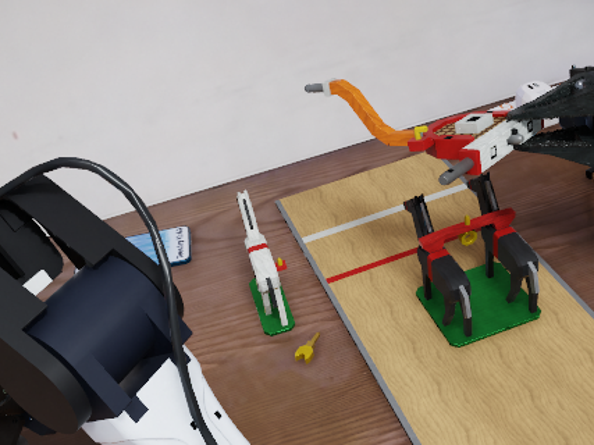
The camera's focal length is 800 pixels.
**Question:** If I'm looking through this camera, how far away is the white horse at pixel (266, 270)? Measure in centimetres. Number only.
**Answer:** 89.7

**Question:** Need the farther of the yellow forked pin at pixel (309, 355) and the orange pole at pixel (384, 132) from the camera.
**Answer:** yellow forked pin

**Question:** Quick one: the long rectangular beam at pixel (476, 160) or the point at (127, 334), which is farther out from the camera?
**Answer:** long rectangular beam at pixel (476, 160)

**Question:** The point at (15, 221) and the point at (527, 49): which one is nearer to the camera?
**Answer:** point at (15, 221)

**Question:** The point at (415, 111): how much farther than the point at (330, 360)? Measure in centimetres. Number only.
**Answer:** 34.2

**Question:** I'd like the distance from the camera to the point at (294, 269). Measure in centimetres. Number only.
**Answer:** 102.4

